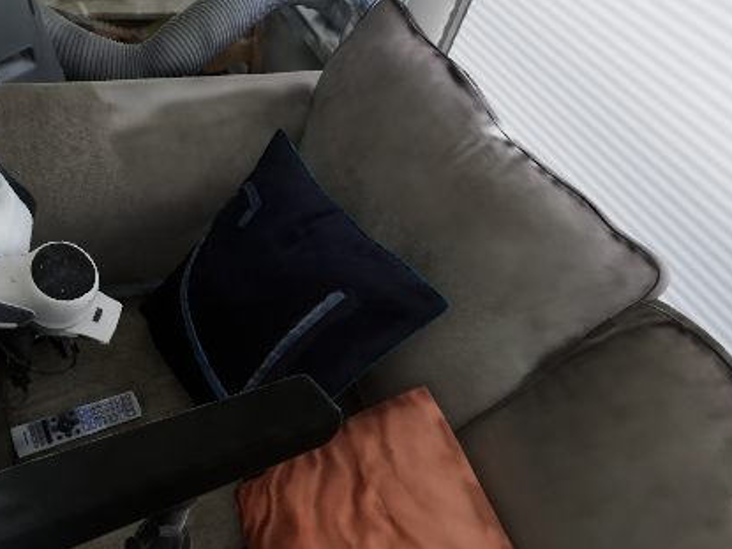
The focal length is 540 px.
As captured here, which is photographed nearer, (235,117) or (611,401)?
(611,401)

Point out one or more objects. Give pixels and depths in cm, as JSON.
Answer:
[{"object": "navy blue pillow", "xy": [306, 281], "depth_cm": 75.5}, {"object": "silver remote", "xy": [73, 422], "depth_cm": 76.2}]

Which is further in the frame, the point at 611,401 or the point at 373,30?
the point at 373,30

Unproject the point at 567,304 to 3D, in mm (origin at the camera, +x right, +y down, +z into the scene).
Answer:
(254, 42, 746)

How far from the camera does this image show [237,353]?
772 millimetres

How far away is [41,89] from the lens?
2.863 ft

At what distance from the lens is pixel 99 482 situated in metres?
0.20

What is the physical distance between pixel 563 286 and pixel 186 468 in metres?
0.63

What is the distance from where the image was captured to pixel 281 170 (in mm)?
870

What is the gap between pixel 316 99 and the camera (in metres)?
1.07

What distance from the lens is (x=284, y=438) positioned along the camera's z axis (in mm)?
254

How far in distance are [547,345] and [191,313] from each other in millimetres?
516

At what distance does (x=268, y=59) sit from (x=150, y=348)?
5.117 feet

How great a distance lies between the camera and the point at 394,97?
930 millimetres

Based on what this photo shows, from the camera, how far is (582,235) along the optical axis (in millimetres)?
763

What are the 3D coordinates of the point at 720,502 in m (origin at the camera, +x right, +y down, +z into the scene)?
(0.365, 0.241, 0.605)

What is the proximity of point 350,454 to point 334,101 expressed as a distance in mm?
617

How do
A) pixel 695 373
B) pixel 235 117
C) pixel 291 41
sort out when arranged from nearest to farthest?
pixel 695 373 < pixel 235 117 < pixel 291 41
